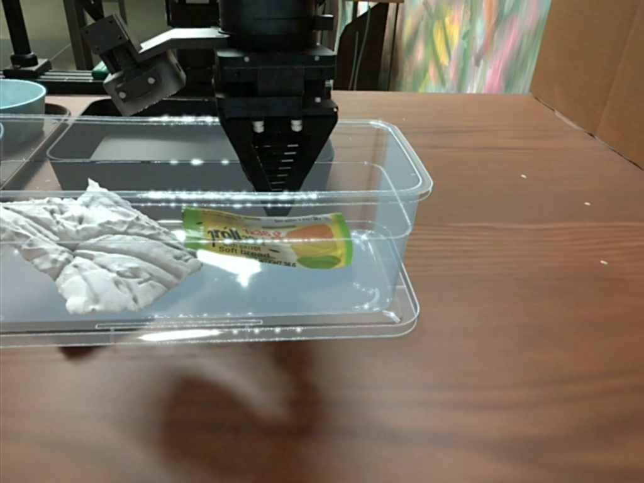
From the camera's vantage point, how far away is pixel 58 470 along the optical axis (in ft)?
0.852

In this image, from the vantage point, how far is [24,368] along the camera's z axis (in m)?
0.314

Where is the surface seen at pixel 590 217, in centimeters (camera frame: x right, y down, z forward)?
(26.9, -2.4, 52.0)

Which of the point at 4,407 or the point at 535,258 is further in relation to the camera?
the point at 535,258

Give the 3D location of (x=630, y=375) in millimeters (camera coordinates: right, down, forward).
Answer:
(200, 87, 336)

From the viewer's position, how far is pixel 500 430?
0.965ft

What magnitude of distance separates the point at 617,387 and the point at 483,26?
3.671 ft

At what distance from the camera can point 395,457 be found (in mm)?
276

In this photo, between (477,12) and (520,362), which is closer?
(520,362)

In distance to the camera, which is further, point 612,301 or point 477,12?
point 477,12

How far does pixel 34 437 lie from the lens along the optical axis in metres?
0.275

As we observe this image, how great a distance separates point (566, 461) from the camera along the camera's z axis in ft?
0.917

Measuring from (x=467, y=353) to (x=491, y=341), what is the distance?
2.3 cm

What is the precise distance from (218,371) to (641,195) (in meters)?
0.501

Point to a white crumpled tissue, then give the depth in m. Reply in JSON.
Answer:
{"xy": [82, 309], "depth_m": 0.326}

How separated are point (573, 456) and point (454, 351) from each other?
0.301 feet

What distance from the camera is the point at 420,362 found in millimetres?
336

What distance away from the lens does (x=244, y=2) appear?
0.284m
